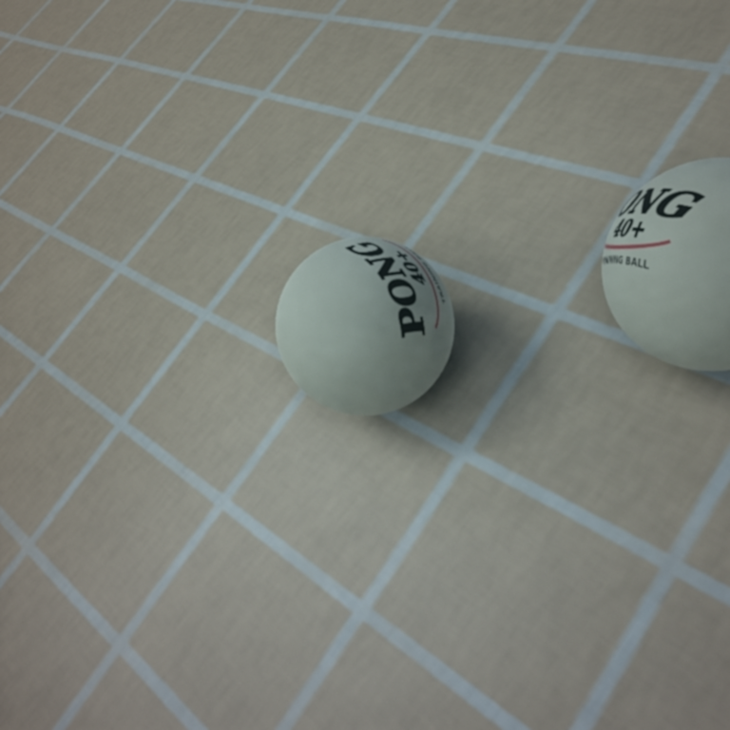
- pixel x=500, y=180 depth (cm): 20.7
- camera range to the white table tennis ball near x=355, y=311 (cm): 15.3
- pixel x=126, y=124 rearward offset from pixel x=353, y=452 (cm): 11.8
- Euclidean distance pixel x=353, y=452 to the white table tennis ball near x=355, y=311 (cm): 4.3
- farther item, pixel x=197, y=26 vs pixel x=376, y=244: pixel x=197, y=26
- depth of pixel x=283, y=620 (cm): 16.8
- depth at pixel x=490, y=497 (cm): 16.3
- pixel x=500, y=180 / pixel x=126, y=124 distance (cm): 16.6
